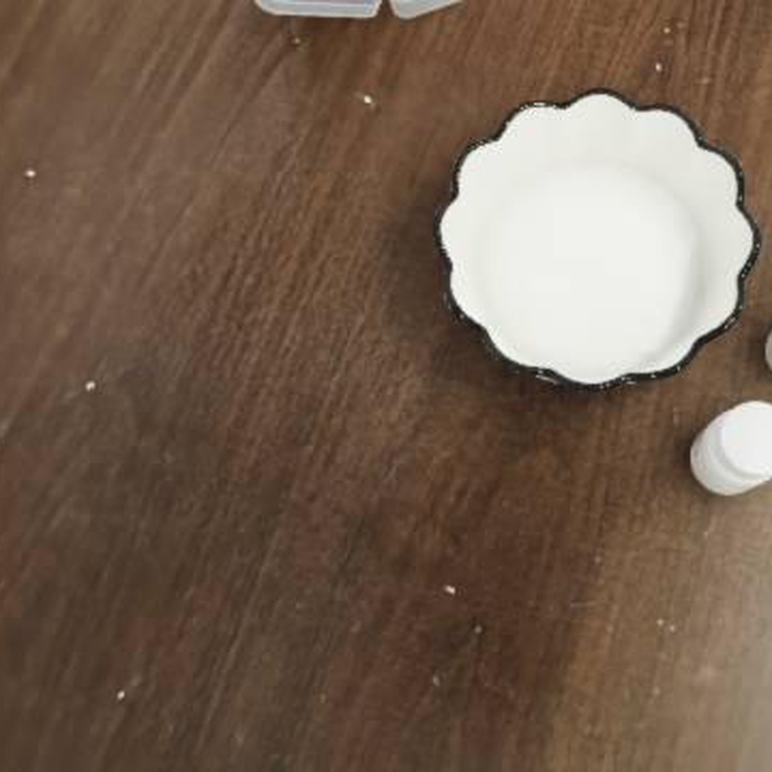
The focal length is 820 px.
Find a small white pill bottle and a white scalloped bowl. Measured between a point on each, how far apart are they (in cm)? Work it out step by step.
Small white pill bottle: at (708, 459), depth ≈ 33.9 cm
White scalloped bowl: at (622, 275), depth ≈ 39.1 cm
Gap across the image ≈ 8.8 cm
Depth gap = 39.1 - 33.9 = 5.2 cm
Distance = sqrt(gap across the image^2 + depth gap^2) = sqrt(8.8^2 + 5.2^2) = 10.2 cm
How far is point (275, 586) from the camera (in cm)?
37.1
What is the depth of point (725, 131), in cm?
41.4
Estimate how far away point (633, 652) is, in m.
0.357
